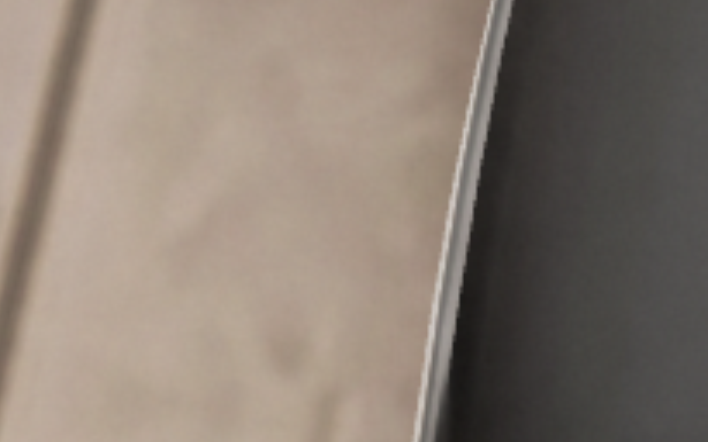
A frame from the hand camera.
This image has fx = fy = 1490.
Give me the range from the camera to the spot at (402, 423). I need it in centimeters.
roughly 18.9 cm
what depth is the spot at (381, 50) at
I need it in centimeters.
roughly 19.8 cm
Looking at this photo, what's the depth of the spot at (654, 25), in centimeters?
roughly 17.4 cm
what depth is the spot at (354, 43) at
I need it in centimeters.
roughly 19.8 cm
Give an estimate of the distance between the spot at (682, 46) and the spot at (381, 50). I need it in centimeters.
roughly 4.2 cm
Between the spot at (354, 43) and the spot at (402, 423), what's the distance, in centimeters?
roughly 5.0 cm
Estimate the distance from the camera to the spot at (119, 257). I need it in centimeters.
roughly 19.3 cm
